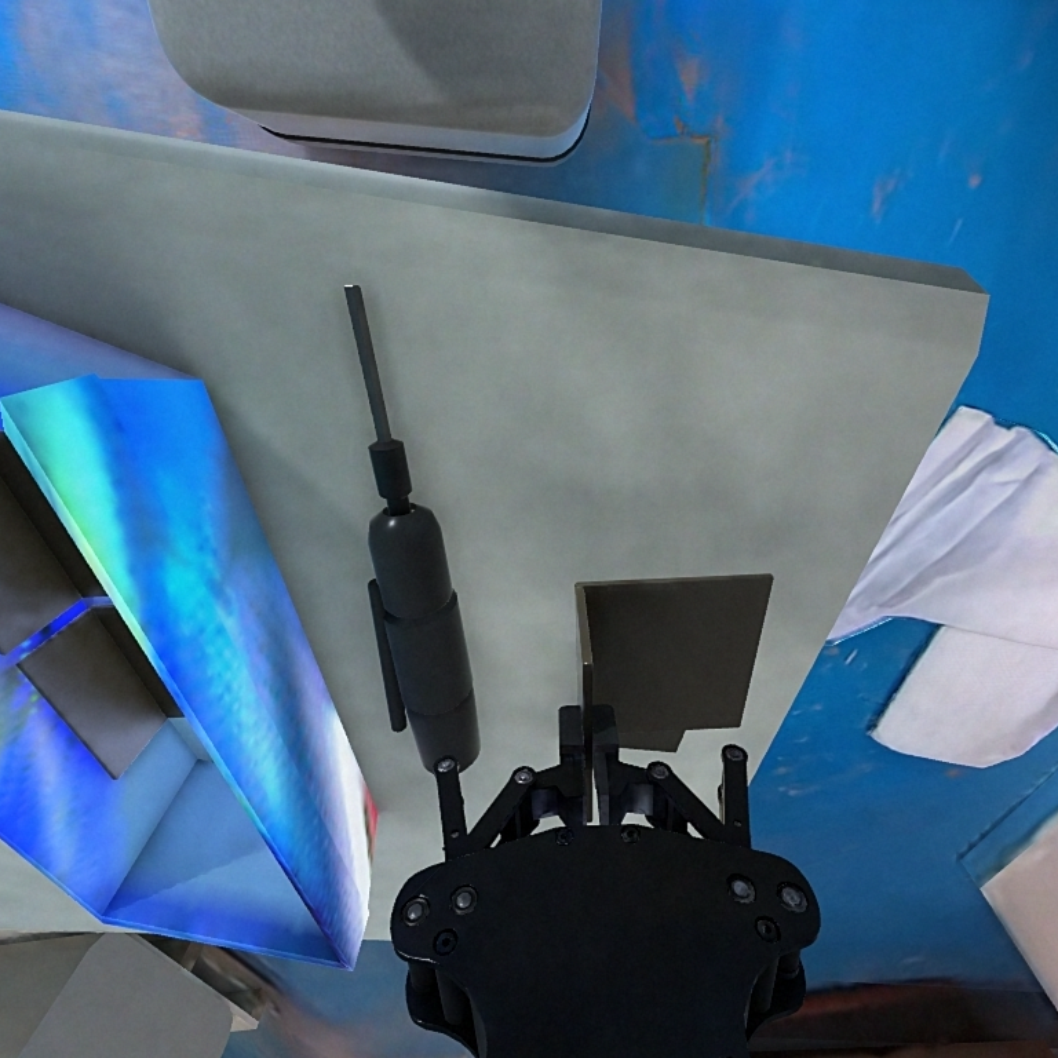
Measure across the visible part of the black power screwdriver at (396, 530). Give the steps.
True size: about 2.9 cm
Edges: (368, 535), (439, 523)
Size in pixels = sqrt((439 - 368)^2 + (535 - 523)^2) = 72 px
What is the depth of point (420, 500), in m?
0.217
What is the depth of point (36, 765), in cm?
21.4
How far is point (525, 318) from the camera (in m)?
0.181
